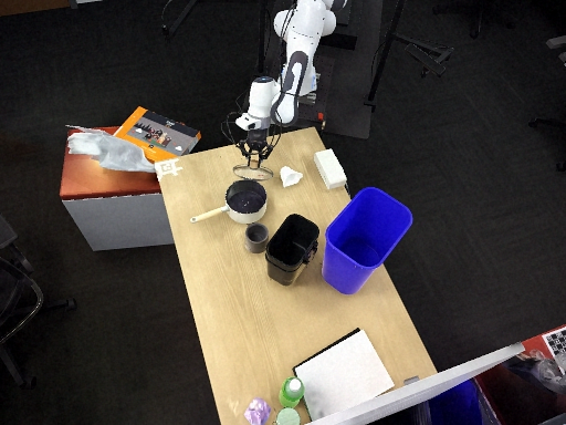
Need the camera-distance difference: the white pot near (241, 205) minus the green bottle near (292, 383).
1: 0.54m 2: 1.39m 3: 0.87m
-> 1
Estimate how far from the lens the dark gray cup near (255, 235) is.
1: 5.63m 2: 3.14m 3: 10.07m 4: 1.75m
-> 4
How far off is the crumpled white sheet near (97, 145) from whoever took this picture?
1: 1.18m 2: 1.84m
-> 2
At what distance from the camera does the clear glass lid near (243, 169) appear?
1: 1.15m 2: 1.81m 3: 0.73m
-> 2
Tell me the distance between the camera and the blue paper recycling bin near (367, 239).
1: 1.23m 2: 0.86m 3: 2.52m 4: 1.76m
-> 4
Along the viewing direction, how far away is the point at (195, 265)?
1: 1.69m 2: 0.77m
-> 1
